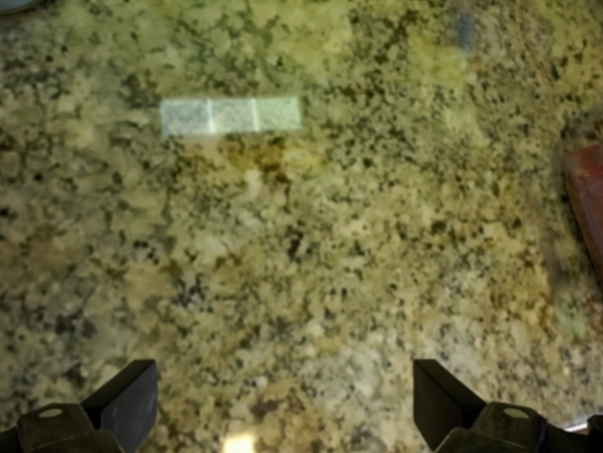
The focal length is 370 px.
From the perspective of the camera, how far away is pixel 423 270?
0.308m

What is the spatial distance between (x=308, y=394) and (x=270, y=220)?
12.9cm

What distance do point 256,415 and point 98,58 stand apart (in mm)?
286

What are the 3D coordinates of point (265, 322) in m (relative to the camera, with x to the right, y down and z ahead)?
(-0.026, 0.070, 0.270)

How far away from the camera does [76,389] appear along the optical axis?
233 mm

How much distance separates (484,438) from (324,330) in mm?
222

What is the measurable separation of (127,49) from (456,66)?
0.950ft

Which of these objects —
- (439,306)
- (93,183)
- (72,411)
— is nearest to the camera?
(72,411)

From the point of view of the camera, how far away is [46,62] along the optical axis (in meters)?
0.270

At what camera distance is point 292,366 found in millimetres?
268

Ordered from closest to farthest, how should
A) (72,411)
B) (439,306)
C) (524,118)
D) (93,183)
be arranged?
1. (72,411)
2. (93,183)
3. (439,306)
4. (524,118)

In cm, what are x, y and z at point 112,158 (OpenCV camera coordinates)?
(-13.7, -4.9, 26.7)

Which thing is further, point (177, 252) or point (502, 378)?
point (502, 378)

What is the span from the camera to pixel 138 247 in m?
0.259

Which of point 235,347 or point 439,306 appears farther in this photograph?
point 439,306

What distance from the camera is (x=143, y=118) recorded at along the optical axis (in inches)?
10.97

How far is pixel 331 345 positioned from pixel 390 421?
71 mm

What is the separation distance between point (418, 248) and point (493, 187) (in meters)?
0.097

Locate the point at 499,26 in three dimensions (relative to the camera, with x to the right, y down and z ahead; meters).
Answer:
(0.197, -0.199, 0.383)

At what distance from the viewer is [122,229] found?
0.850 feet

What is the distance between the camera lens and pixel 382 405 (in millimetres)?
278

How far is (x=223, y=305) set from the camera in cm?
26.5
